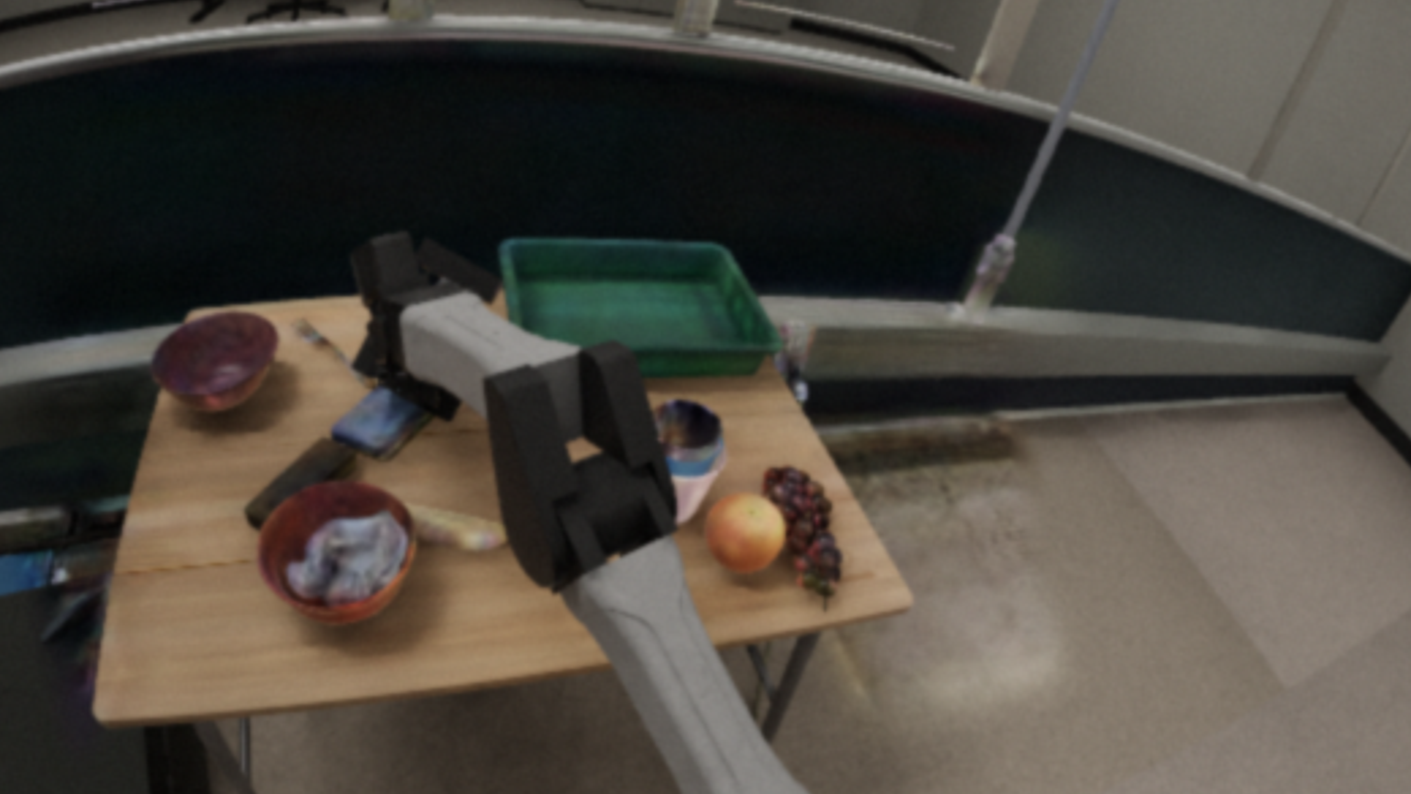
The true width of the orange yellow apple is 76 millimeters.
